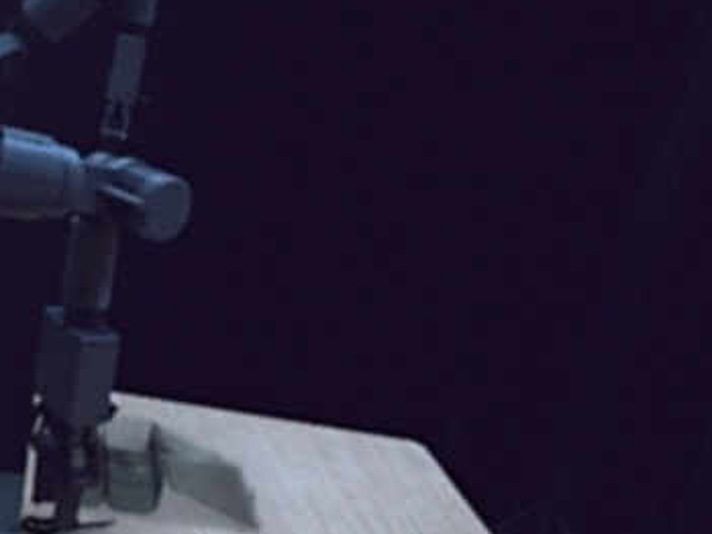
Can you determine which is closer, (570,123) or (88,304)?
(88,304)

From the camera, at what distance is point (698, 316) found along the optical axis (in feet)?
8.14

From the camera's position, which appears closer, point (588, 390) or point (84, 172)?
point (84, 172)

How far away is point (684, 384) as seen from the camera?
8.159ft

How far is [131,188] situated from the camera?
920 mm

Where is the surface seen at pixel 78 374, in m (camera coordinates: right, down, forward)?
(-0.266, 0.103, 0.976)

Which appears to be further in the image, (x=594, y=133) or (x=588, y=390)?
(x=594, y=133)

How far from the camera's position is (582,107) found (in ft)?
8.42

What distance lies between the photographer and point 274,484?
1.34m

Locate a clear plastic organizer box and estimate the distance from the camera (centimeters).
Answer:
[125, 473], 119.4 centimeters

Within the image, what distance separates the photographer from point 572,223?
261.4 centimetres

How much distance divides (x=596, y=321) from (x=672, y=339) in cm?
25.2

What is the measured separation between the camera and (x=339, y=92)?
8.273 ft

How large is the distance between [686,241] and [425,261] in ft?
1.96

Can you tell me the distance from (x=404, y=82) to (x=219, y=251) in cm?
60.8

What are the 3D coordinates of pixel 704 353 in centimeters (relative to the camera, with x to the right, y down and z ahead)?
(78.0, 19.7, 244.3)

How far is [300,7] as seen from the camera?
2.45 metres

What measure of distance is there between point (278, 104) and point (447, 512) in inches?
52.66
